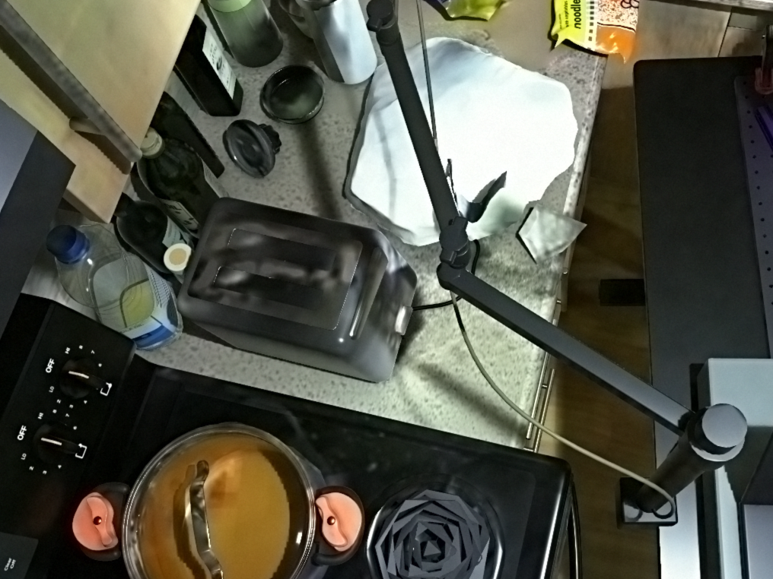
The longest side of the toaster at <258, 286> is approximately 0.30 meters.
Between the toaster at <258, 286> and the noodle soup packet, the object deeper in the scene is the noodle soup packet.
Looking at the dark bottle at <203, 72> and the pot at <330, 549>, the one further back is the dark bottle.
